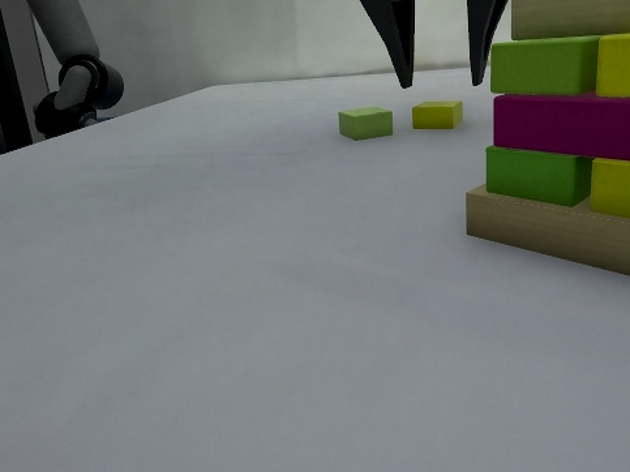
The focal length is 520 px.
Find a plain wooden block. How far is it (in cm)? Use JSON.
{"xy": [578, 1], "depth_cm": 14.3}
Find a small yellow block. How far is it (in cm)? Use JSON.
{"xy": [444, 116], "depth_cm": 34.0}
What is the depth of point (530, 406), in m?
0.094
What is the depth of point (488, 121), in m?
0.356
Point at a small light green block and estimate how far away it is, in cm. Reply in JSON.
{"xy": [360, 120], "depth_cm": 32.9}
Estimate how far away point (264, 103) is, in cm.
56.3
